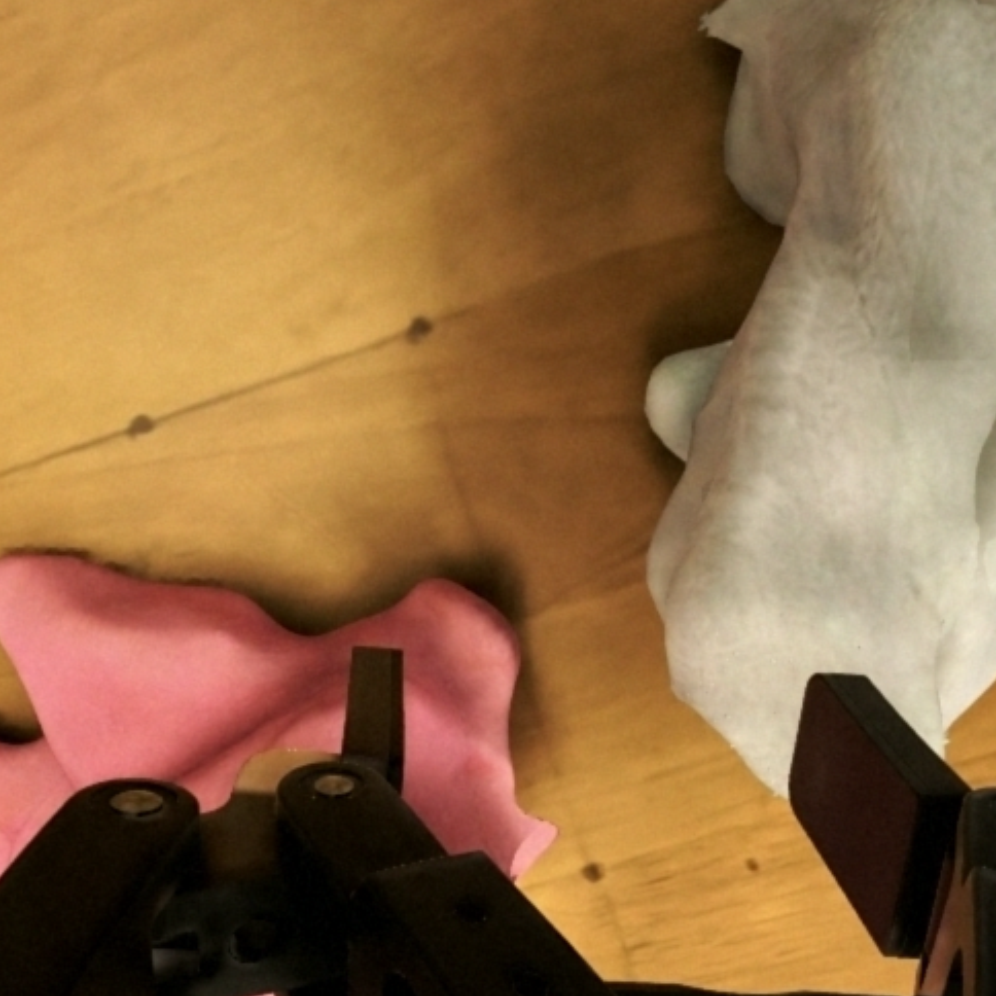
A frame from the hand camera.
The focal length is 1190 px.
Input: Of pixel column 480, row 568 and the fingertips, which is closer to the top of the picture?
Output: pixel column 480, row 568
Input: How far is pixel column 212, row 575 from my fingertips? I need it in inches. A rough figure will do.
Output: around 6 in
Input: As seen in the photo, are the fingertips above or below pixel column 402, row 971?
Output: above
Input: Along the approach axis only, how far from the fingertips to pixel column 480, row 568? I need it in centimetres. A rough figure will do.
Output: around 12 cm
